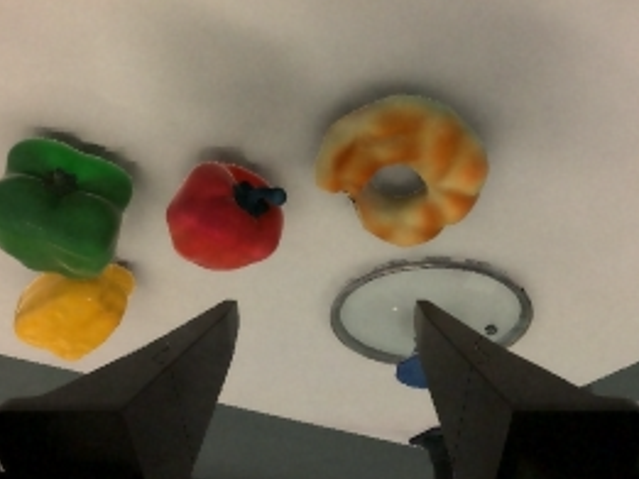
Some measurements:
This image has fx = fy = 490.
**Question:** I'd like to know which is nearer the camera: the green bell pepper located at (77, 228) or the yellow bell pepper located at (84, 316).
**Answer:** The green bell pepper

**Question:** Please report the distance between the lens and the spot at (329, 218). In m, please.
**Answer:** 0.344 meters

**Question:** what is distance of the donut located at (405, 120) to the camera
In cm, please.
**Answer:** 25.3 centimeters

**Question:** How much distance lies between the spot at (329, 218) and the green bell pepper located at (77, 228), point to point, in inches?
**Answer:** 6.1 inches

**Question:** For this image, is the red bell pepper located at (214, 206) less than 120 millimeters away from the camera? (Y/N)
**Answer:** N

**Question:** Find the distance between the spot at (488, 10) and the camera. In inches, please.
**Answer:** 8.9 inches

